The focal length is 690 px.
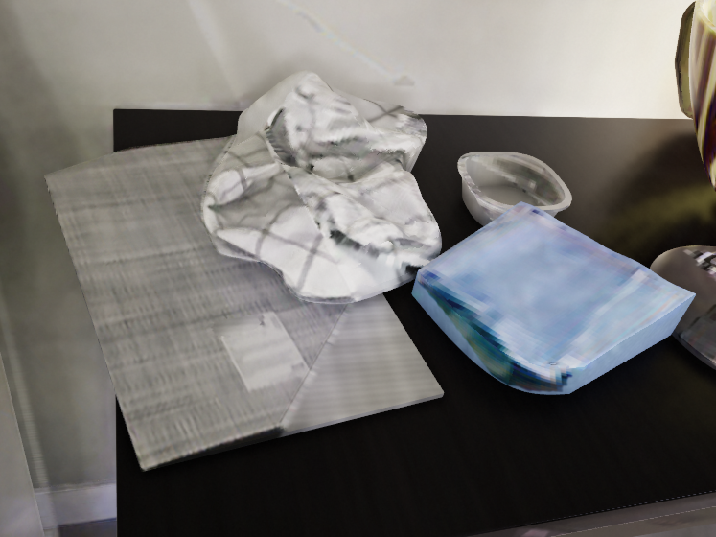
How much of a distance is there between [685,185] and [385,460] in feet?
1.637

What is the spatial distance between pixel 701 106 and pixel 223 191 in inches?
17.44

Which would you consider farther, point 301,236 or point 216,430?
point 301,236

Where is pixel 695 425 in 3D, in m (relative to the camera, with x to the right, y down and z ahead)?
(0.225, 0.104, 0.464)

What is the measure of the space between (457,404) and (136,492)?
20.1cm

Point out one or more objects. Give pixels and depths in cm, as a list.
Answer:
- place mat (170, 300): 46.9 cm
- checked towel (270, 198): 51.9 cm

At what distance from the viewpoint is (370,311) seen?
49.3 cm

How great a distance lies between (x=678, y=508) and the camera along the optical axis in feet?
1.402

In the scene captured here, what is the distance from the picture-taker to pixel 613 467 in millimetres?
426

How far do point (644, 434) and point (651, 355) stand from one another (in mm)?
81

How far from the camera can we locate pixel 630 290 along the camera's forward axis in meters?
0.501

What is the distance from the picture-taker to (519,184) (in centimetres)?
65.9

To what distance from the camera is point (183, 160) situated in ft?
1.982

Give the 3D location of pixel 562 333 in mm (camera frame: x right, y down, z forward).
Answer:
(137, 43, 465)

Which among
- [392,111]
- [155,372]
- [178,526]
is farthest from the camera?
[392,111]

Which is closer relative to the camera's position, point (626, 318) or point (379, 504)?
point (379, 504)

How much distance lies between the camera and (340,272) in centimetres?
49.3

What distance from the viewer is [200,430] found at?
1.288 ft
